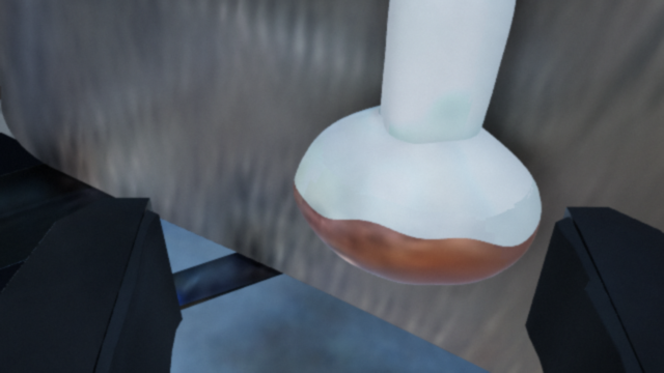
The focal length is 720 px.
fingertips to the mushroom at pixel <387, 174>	4.8 cm.
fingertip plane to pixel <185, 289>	8.0 cm.
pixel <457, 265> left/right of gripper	Right.
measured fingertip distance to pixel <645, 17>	8.6 cm.
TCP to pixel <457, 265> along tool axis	3.2 cm.
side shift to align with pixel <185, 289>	4.9 cm left.
